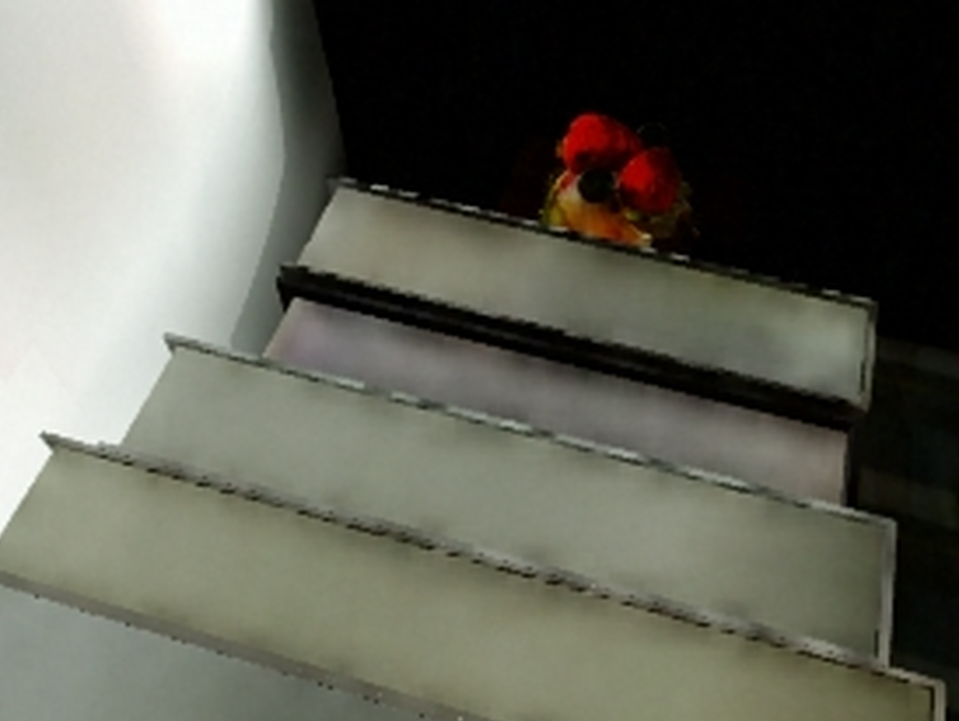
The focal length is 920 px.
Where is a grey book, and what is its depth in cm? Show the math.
Pixel: (799, 327)
Edges: (318, 227), (874, 360)
Size in pixels = sqrt((874 - 318)**2 + (360 - 227)**2) = 572 px
True size ~ 15.3 cm
Distance = focal length * true size / size in pixels = 920 * 15.3 / 572 = 24.6 cm
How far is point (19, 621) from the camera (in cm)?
17.0
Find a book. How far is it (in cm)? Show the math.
Pixel: (841, 551)
Edges: (151, 388), (892, 594)
Size in pixels = sqrt((892 - 151)**2 + (594 - 388)**2) = 769 px
True size ~ 15.9 cm
Distance = focal length * true size / size in pixels = 920 * 15.9 / 769 = 19.0 cm
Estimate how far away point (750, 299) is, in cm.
24.5
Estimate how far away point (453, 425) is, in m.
0.20
